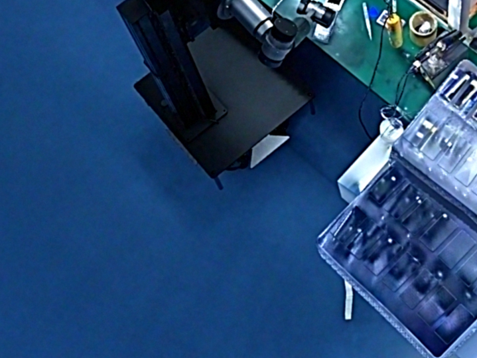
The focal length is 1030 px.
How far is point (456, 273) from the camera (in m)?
3.023
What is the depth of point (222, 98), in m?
3.887
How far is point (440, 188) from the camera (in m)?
3.085
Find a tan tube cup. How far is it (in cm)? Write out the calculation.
Location: (430, 17)
Edges: (423, 10), (423, 46)
Apparent span = 46 - 10 = 36 px
Real span ≈ 12.2 cm
Distance = focal length × real span / apparent span = 1030 × 12.2 / 36 = 349.1 cm
